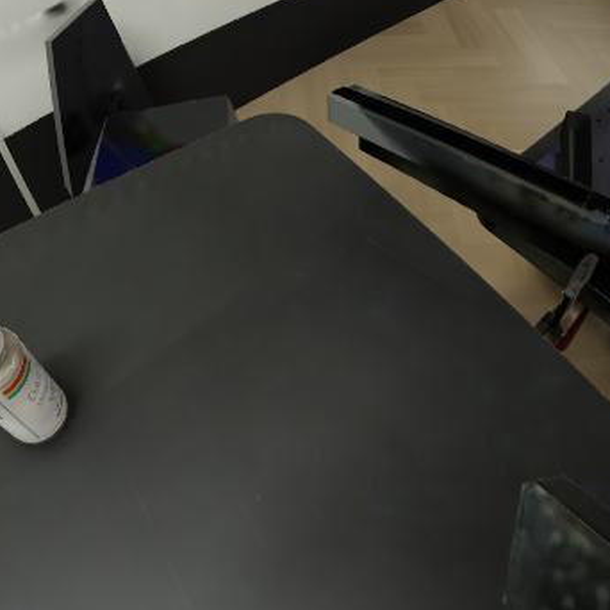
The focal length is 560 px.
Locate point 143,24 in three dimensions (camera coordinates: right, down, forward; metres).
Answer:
(-0.429, -0.738, 1.297)

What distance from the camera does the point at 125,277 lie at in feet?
1.432

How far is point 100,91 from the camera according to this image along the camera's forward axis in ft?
3.903

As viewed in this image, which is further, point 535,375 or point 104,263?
point 104,263

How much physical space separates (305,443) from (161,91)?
1.385 m

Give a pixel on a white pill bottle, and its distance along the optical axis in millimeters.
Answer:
(11, 377), 295 millimeters

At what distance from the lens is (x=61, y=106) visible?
113.9cm

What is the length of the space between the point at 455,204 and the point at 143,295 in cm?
119.1

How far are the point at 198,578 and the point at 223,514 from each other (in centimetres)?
4.4

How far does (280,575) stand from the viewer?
308 mm

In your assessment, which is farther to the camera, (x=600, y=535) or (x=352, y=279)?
(x=352, y=279)

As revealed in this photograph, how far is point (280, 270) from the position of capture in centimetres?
43.5

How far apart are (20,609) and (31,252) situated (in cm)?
30.3

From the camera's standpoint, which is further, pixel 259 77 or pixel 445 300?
pixel 259 77

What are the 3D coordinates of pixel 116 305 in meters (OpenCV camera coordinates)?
(-0.147, 0.003, 0.421)

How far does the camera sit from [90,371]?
1.274 ft

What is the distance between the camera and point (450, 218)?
1.429m

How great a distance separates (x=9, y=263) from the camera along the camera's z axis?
1.471ft
